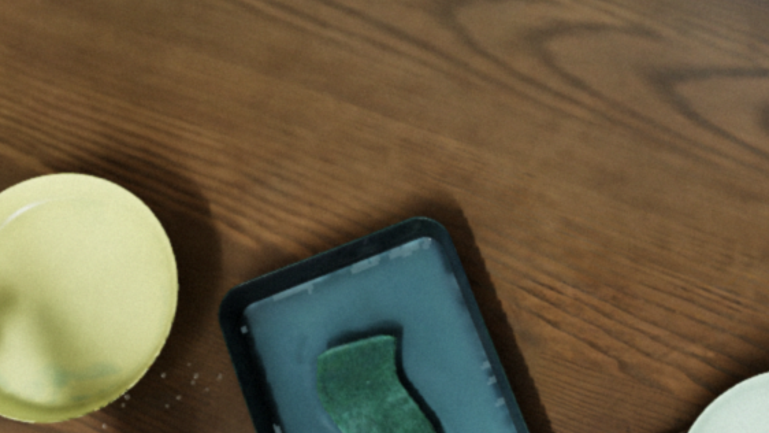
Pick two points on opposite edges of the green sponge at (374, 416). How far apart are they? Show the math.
Actual size ≈ 5.8 cm
Edges: (340, 429), (414, 402)
Size in pixels = √((414 − 340)² + (429 − 402)²) = 79 px
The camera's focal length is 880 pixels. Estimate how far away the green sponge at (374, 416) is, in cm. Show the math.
Depth = focal length × actual size ÷ size in pixels = 880 × 5.8 ÷ 79 = 64.6 cm
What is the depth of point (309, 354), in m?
0.684
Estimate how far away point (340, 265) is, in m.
0.690
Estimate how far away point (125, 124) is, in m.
0.745
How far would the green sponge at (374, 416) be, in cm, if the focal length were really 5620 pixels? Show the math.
Depth = focal length × actual size ÷ size in pixels = 5620 × 5.8 ÷ 79 = 412.6 cm
